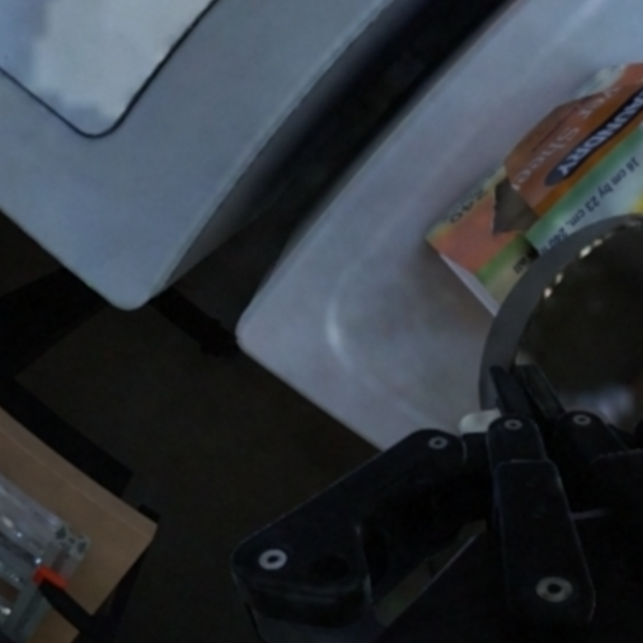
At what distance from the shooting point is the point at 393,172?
330 millimetres

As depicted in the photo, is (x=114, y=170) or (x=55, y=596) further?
(x=55, y=596)

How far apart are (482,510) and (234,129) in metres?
0.28

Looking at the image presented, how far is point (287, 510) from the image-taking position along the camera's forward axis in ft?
4.84

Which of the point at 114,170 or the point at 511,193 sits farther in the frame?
the point at 114,170

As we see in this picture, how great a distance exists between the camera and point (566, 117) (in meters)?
0.26

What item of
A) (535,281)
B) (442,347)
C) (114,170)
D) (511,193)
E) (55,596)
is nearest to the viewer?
(535,281)

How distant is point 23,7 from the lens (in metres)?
0.29

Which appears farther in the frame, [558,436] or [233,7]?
[233,7]

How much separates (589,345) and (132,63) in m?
0.31

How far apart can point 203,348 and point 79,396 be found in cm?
43.6

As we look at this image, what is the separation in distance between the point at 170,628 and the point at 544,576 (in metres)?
1.97

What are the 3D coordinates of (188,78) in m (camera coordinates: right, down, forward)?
(-0.088, -0.153, 0.313)

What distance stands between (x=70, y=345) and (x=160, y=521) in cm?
58.0

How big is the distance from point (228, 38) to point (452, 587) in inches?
12.96

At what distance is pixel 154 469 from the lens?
143.8cm

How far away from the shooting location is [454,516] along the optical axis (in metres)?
0.11

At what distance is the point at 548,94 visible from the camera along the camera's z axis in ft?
1.03

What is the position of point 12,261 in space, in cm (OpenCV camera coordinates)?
(-82.7, -15.8, 126.9)

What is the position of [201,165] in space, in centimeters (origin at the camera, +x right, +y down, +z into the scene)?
(-7.8, -9.8, 32.9)

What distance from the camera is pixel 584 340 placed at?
0.21 meters

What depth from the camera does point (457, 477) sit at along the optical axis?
0.11 m

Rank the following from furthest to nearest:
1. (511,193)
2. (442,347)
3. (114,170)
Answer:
(442,347) > (114,170) > (511,193)
